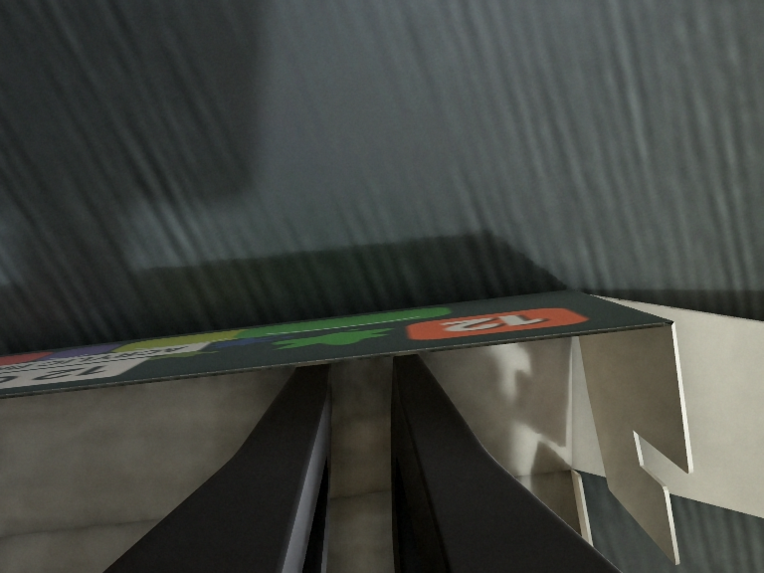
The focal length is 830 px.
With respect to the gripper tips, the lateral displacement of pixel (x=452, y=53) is 1.2 cm to the right.
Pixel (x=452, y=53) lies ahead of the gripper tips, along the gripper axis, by 1.0 cm.
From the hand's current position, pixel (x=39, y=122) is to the left.
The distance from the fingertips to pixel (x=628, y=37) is 5.8 cm.
